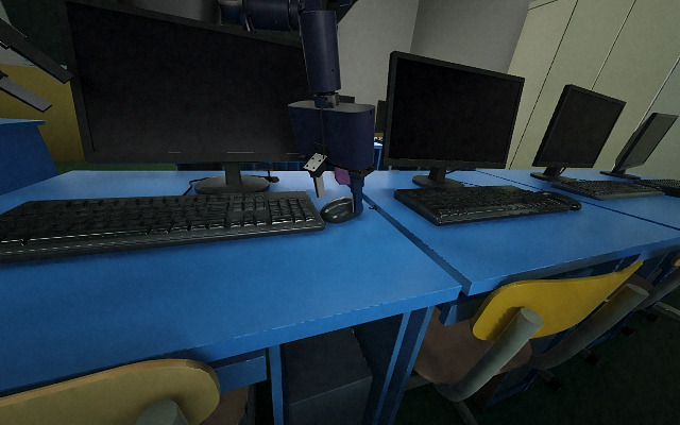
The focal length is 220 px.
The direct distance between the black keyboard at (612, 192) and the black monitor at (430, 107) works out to 72.9 centimeters.
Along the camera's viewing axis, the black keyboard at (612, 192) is 74.7 centimeters out.
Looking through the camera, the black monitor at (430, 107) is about 60.9 centimeters away.
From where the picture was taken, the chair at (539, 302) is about 31.6 centimeters away.
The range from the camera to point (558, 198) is 62.0 centimeters.
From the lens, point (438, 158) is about 65.8 centimeters away.
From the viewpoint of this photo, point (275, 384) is 34.1 centimeters away.
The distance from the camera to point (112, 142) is 40.2 centimeters.
